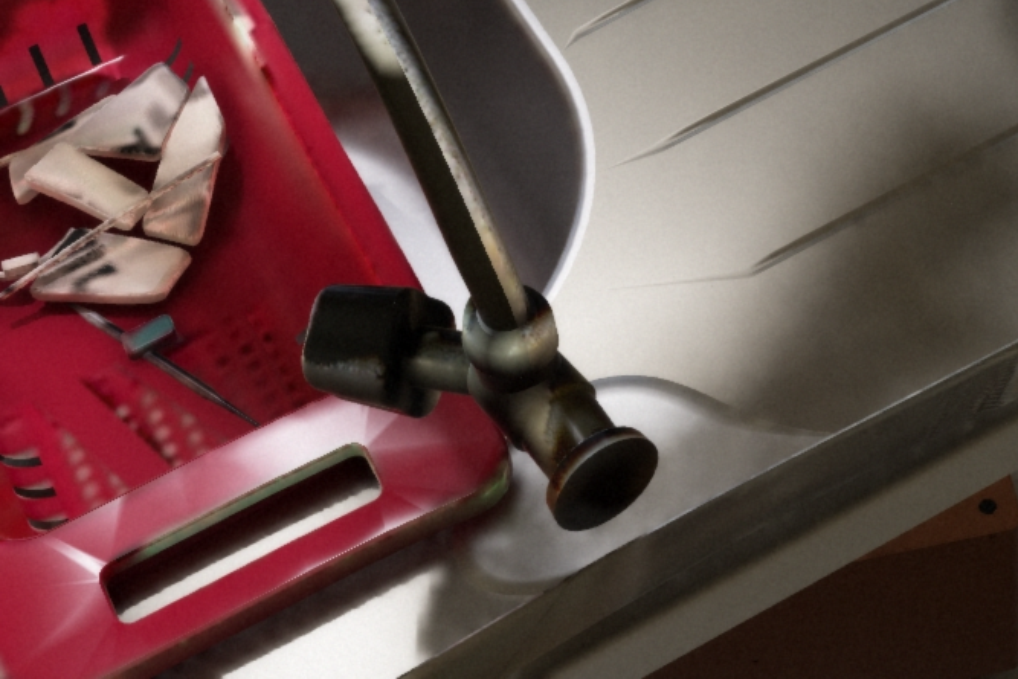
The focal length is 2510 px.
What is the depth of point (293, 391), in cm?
101.1
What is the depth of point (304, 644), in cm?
87.9
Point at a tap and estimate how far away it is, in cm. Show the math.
Pixel: (574, 423)
Opposite edges: (462, 327), (639, 494)
Span in pixels = √((639 - 462)² + (494 - 327)²) = 243 px
Physical span ≈ 7.8 cm
Distance = focal length × physical span / span in pixels = 2510 × 7.8 / 243 = 80.6 cm
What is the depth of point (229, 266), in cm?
105.3
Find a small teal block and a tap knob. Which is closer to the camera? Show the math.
Small teal block: at (162, 331), depth ≈ 103.1 cm
Tap knob: at (344, 344), depth ≈ 81.4 cm
Compare the depths: 81.4 < 103.1
Closer: tap knob
